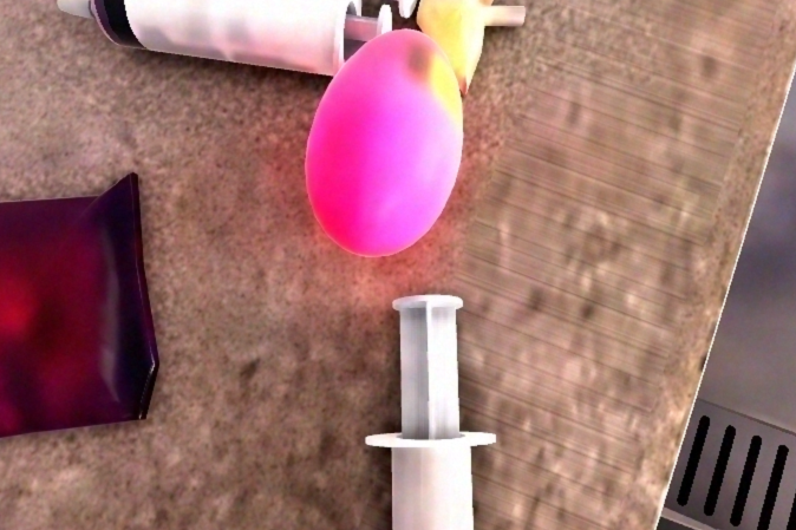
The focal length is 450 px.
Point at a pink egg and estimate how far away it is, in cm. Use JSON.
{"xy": [371, 136], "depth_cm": 15.9}
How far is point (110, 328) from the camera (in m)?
0.205
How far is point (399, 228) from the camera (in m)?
0.172
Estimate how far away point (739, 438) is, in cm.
89.1
